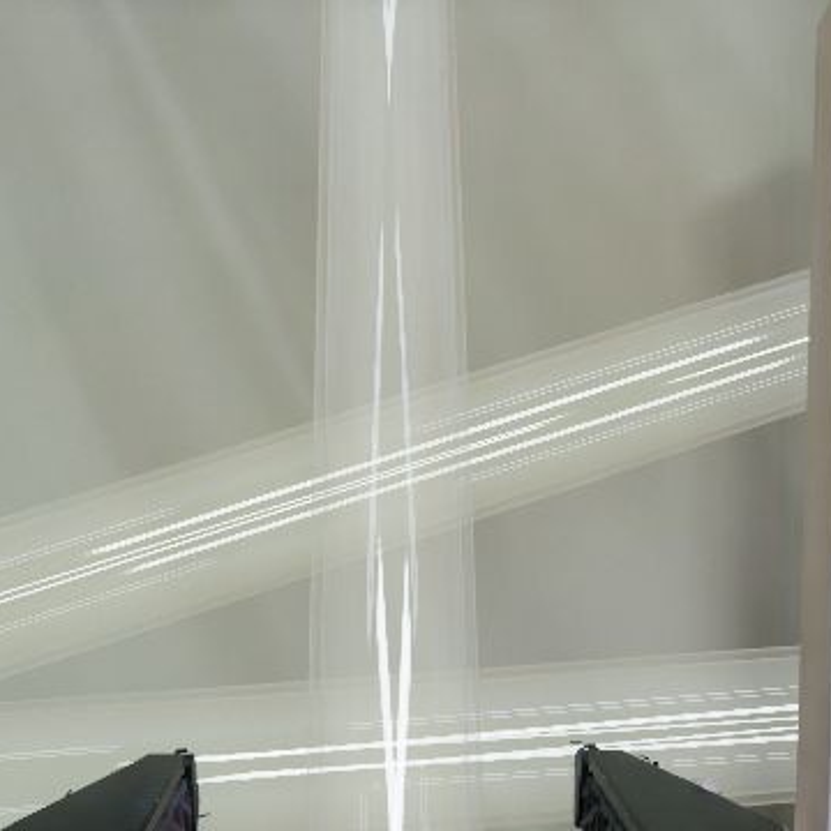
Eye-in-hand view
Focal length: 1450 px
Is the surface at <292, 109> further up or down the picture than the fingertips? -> The surface at <292, 109> is further up in the picture.
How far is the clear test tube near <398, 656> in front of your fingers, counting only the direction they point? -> Still 2.3 cm.
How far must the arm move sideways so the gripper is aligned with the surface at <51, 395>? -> Approximately 3.4 cm to the left.
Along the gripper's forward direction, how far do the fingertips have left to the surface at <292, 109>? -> Still 9.4 cm.
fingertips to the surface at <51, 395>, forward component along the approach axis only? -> I'd say 6.8 cm.
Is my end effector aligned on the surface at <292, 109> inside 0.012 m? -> nope
